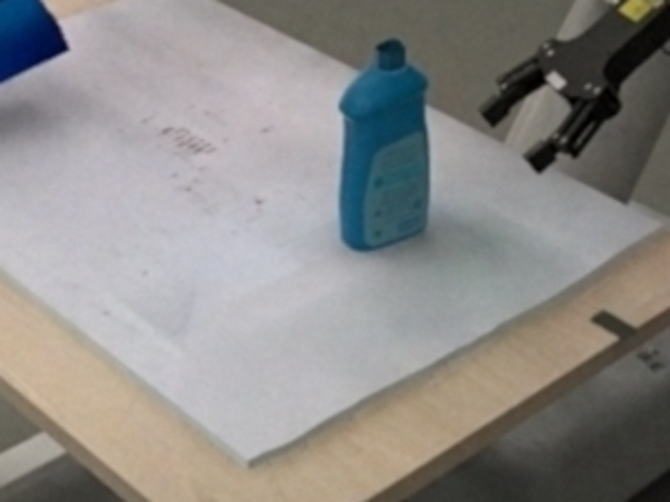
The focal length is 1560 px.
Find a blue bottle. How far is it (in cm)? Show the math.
Position in the image: (388, 214)
Edge pixels: (384, 40), (384, 248)
Size in the image = 248 - 40 = 208 px
True size: about 19.2 cm
Distance = focal length * true size / size in the image = 1560 * 19.2 / 208 = 144.0 cm
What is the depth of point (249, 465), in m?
1.21
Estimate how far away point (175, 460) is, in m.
1.23
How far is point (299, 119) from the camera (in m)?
1.65
